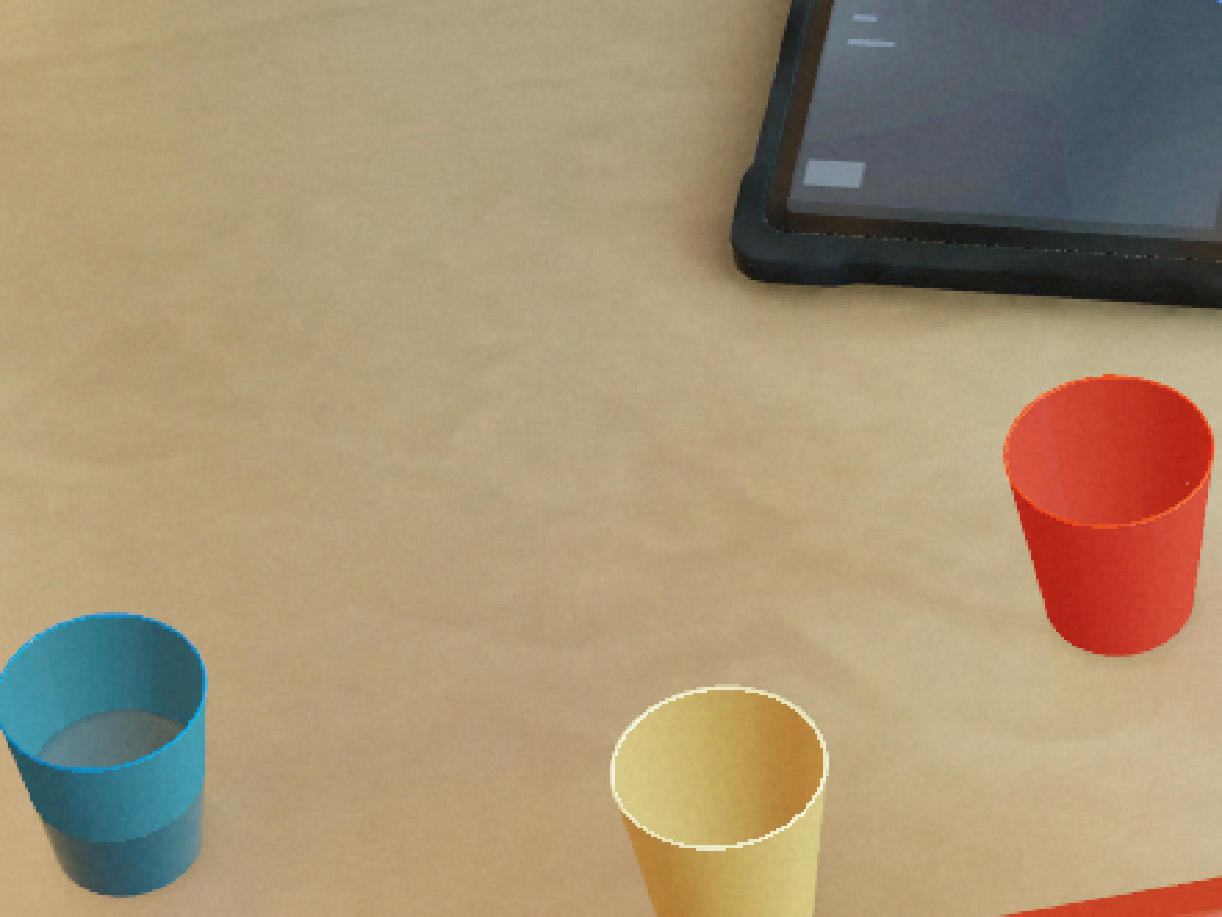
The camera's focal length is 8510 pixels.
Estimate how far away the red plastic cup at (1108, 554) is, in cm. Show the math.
Real span ≈ 10.7 cm
Edge pixels: (1108, 374), (1108, 655)
Span in the image = 655 − 374 = 281 px
Distance from the camera = focal length × real span ÷ span in the image = 8510 × 10.7 ÷ 281 = 324.0 cm
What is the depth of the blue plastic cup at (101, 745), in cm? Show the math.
Real span ≈ 10.5 cm
Edge pixels: (101, 612), (101, 894)
Span in the image = 894 − 612 = 282 px
Distance from the camera = focal length × real span ÷ span in the image = 8510 × 10.5 ÷ 282 = 316.9 cm
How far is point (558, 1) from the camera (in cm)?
351.0
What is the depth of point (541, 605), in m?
3.267
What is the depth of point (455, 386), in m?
3.356
